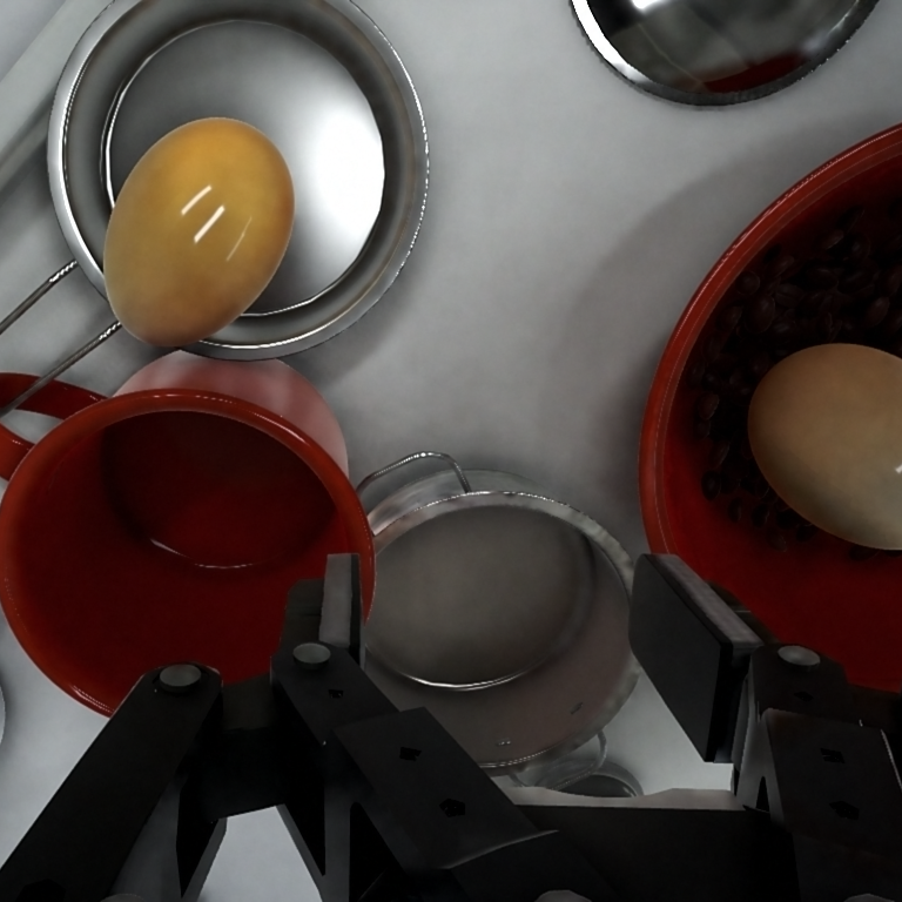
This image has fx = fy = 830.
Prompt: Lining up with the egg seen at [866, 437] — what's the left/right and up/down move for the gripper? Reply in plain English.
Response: Move 9.3 cm to the right and 2.3 cm up to align with the egg seen at [866, 437].

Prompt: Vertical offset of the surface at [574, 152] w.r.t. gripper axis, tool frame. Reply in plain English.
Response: Offset is 9.0 cm up.

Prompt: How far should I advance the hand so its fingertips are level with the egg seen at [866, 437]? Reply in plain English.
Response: The egg seen at [866, 437]: 3.4 cm.

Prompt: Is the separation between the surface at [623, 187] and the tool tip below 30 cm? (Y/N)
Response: Y

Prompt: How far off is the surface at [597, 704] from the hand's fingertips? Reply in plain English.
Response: My estimate: 11.6 cm.

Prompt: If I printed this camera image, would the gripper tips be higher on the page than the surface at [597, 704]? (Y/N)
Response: Y.

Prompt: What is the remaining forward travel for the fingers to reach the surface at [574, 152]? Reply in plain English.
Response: Estimated 10.5 cm.

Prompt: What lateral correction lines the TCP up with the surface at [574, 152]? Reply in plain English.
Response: 3.9 cm to the right or so.

